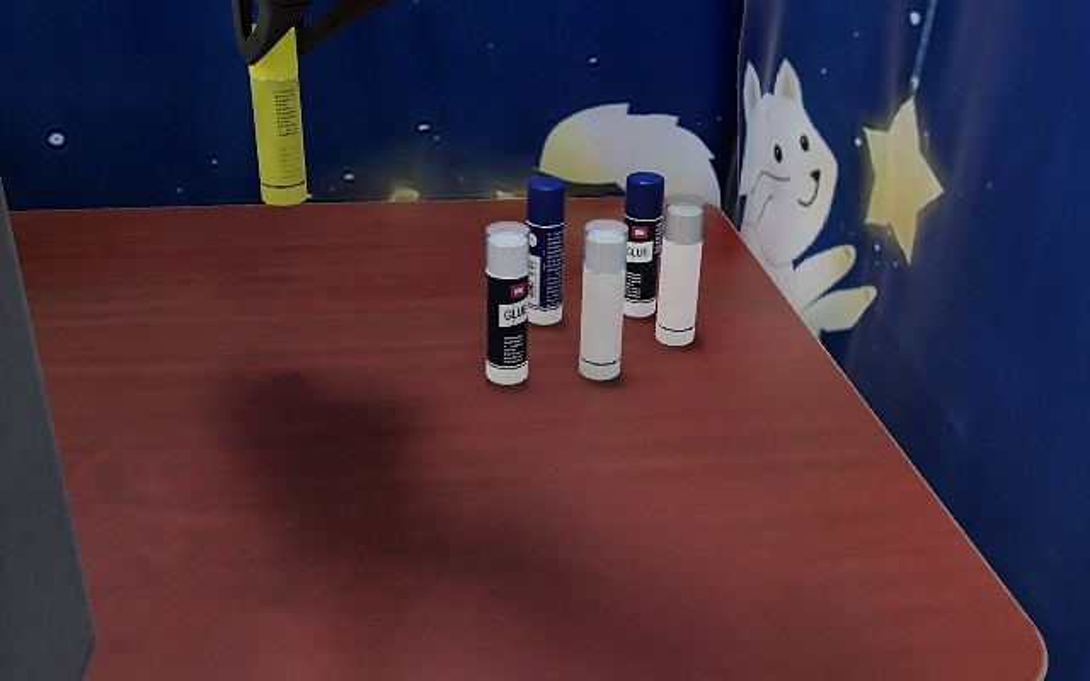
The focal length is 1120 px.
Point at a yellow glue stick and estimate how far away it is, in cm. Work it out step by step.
Location: (273, 108)
Endpoints: (274, 80), (284, 205)
Apparent size = sqrt((284 - 274)^2 + (205 - 80)^2) = 125 px
True size: about 6.9 cm
Depth = focal length * true size / apparent size = 1120 * 6.9 / 125 = 61.8 cm
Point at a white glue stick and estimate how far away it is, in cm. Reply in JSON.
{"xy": [610, 295], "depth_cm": 64.7}
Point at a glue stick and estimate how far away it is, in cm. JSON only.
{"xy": [513, 331], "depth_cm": 64.9}
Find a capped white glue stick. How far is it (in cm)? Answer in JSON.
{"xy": [678, 281], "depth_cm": 69.5}
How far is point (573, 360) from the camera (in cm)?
69.5
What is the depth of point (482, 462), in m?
0.591
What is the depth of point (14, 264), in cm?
22.5
